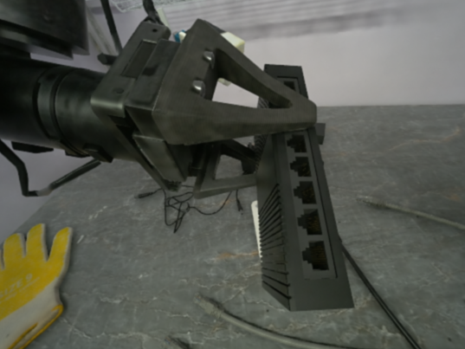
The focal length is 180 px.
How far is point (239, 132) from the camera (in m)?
0.090
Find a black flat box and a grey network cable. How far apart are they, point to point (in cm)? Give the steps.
Black flat box: at (297, 242), depth ~ 7.7 cm
Grey network cable: at (360, 199), depth ~ 30.2 cm
Offset in the image plane ~ 17.0 cm
Depth offset = 30.2 - 7.7 = 22.5 cm
Total distance = sqrt(offset in the image plane**2 + depth offset**2) = sqrt(17.0**2 + 22.5**2) = 28.2 cm
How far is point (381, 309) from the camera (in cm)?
21.3
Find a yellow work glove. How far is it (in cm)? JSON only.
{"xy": [13, 294], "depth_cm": 27.0}
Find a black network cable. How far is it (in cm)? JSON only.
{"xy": [410, 339], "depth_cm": 18.2}
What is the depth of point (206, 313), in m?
0.232
